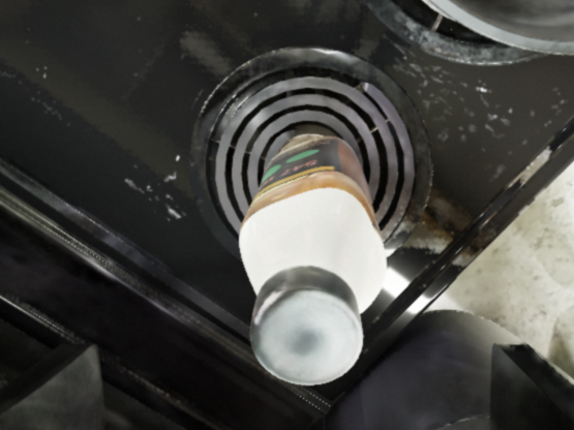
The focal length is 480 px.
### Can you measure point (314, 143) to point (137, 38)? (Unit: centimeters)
14.8 cm.

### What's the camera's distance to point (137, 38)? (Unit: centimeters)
35.1 cm.

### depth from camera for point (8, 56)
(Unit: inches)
14.3 in.

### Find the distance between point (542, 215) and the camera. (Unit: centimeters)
41.5 cm.

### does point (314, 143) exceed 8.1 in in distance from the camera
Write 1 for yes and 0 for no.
1

